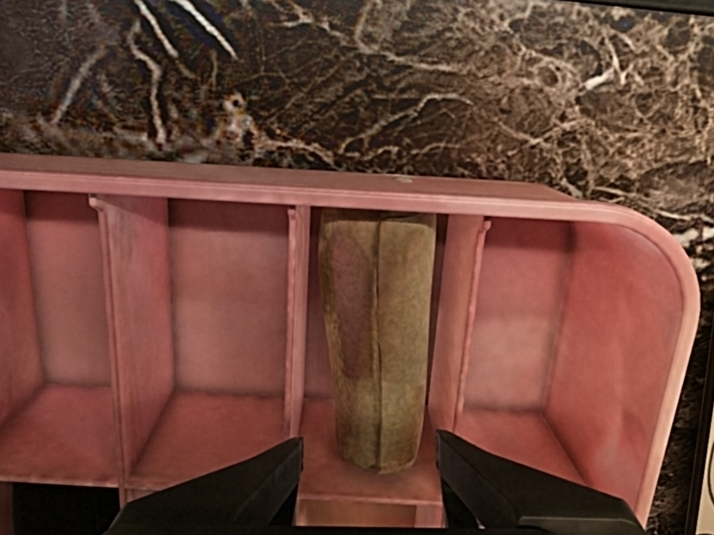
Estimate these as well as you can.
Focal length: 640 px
sensor-to-tan rolled cloth seen at (377, 355) distance (cm): 22.3
point (389, 3) distance to camera (cm): 24.1
distance camera to point (280, 421) (cm): 27.6
point (376, 56) depth from viewpoint (cm): 24.7
